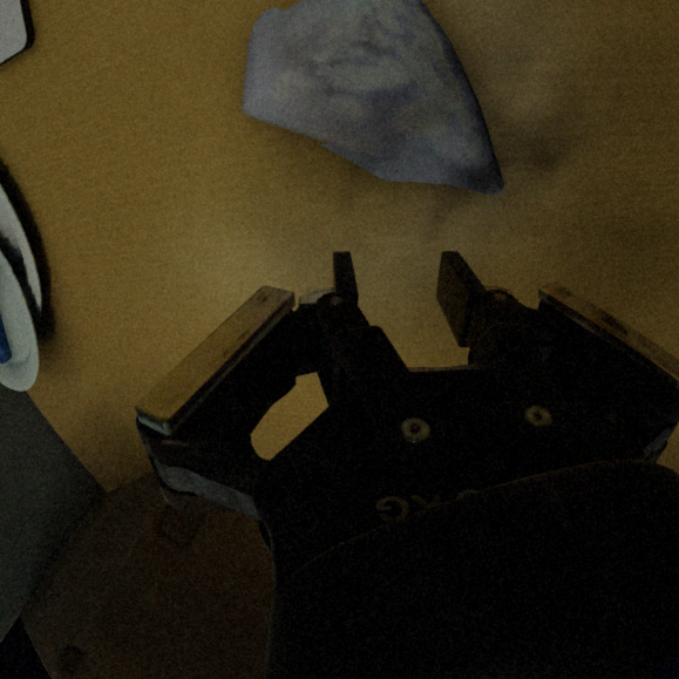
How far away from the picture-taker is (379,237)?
207 millimetres

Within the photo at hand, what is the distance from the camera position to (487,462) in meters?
0.077

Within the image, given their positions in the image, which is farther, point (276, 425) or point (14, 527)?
point (14, 527)

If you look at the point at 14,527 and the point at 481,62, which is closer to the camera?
the point at 481,62

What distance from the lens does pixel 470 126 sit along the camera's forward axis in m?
0.155

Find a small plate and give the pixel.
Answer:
[19,339]

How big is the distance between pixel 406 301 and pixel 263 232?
0.087 meters

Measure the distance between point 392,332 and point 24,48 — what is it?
289 millimetres

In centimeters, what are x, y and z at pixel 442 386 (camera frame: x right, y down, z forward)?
(2.4, 1.1, 9.6)

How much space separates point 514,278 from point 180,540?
0.357m

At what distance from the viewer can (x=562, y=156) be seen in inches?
6.36

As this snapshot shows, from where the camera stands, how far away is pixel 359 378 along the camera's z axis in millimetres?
90

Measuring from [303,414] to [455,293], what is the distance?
191 millimetres

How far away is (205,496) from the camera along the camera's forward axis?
8.6 centimetres

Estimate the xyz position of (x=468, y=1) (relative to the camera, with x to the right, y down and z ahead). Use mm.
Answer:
(57, -133, 127)

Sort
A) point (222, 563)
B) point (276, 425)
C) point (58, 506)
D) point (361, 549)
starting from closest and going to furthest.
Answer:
point (361, 549) < point (276, 425) < point (222, 563) < point (58, 506)

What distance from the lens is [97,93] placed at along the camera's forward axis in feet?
0.590

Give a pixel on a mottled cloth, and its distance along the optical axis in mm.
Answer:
[307,56], 142 mm

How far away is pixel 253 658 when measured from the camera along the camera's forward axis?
0.338 meters
